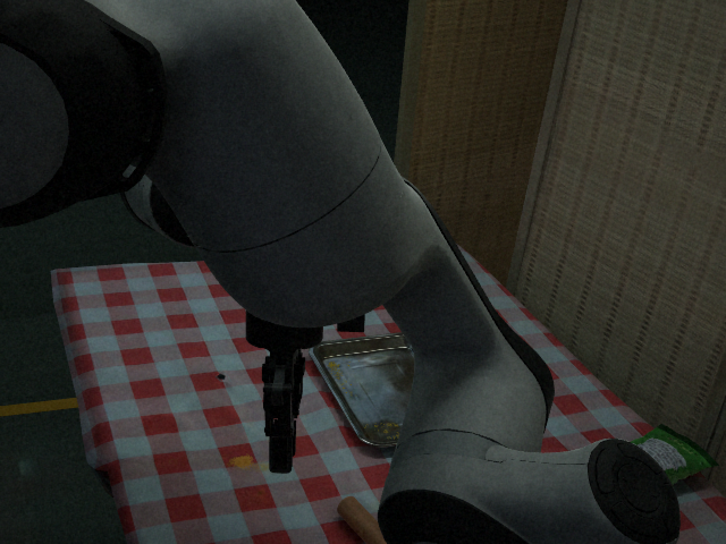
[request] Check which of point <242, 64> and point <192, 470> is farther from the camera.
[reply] point <192, 470>
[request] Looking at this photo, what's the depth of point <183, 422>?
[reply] 125.7 cm
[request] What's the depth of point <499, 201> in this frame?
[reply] 212.8 cm
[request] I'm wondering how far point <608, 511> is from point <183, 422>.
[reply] 78.0 cm
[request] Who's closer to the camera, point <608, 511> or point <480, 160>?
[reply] point <608, 511>
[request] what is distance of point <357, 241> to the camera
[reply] 47.3 cm
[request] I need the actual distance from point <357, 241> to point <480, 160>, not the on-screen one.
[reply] 159.3 cm
